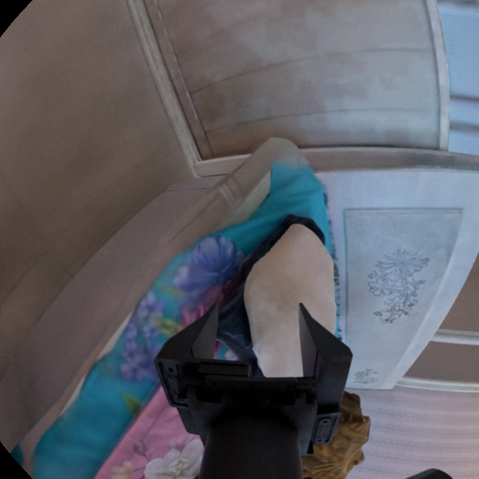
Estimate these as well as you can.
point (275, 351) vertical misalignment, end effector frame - Down by 3 inches
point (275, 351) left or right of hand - Right
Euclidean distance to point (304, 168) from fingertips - 14 inches
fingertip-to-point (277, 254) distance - 3 inches
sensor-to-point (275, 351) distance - 10 inches
